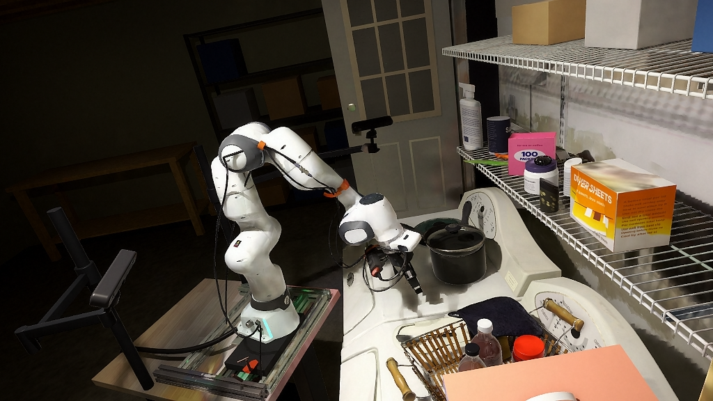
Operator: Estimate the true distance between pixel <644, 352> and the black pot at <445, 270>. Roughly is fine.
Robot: 2 feet.
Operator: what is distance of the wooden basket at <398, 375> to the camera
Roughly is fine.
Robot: 3 feet.
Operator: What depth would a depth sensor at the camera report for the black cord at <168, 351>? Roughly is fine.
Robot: 5 feet.
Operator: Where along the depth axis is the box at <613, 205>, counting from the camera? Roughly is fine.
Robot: 3 feet.
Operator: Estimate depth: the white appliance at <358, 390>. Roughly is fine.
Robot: 4 feet.
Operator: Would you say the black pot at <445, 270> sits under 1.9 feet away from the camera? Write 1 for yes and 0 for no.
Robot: 0
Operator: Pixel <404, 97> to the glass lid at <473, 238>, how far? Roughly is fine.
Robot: 5 feet.
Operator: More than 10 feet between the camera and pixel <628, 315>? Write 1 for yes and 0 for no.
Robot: 0
